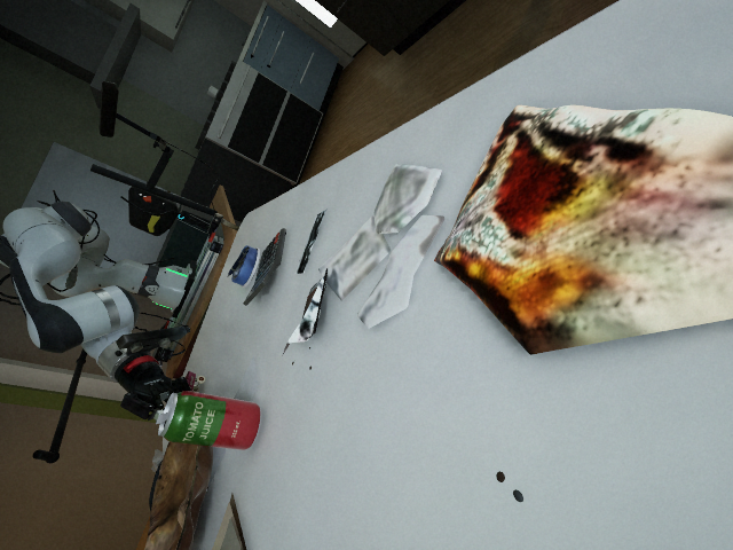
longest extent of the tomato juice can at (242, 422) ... 12.6 centimetres.
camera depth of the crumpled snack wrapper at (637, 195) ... 18.1 centimetres.
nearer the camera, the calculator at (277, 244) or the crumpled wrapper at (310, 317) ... The crumpled wrapper.
